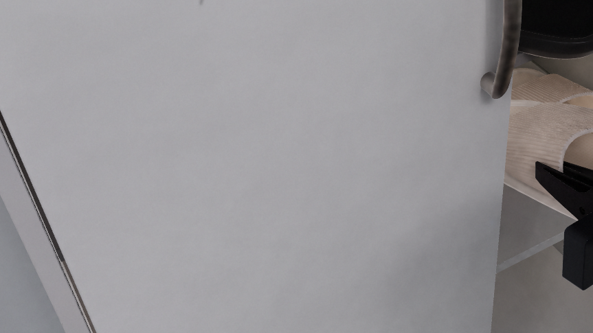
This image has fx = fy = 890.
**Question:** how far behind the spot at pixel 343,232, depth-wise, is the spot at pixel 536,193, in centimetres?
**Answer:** 10.7

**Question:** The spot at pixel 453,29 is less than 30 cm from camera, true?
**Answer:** no

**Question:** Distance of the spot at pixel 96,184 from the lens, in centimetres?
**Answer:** 44.0

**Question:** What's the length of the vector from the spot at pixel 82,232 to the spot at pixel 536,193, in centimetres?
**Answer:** 35.7

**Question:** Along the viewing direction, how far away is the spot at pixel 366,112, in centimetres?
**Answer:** 49.9

